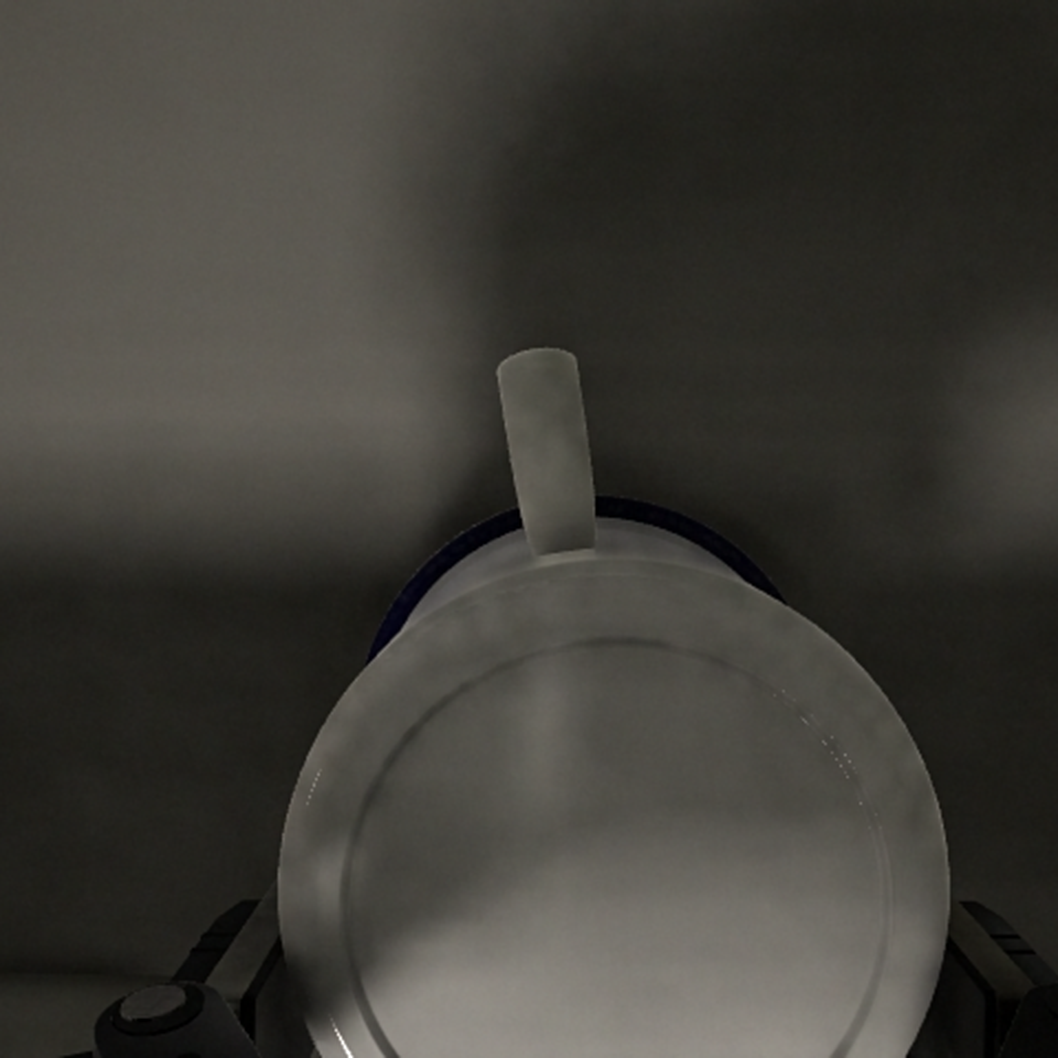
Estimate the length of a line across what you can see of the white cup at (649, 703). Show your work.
Real size ≈ 6.4 cm
Endpoints: (337, 703), (890, 703)
Size in pixels = 890 - 337 = 553 px
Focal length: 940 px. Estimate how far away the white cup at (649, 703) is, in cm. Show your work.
Distance = focal length × real size / size in pixels = 940 × 6.4 / 553 = 10.9 cm
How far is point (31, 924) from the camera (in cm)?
21.7
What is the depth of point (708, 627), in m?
0.107
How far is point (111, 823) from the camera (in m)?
0.215
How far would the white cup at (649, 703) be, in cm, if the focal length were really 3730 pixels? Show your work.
Distance = focal length × real size / size in pixels = 3730 × 6.4 / 553 = 43.2 cm
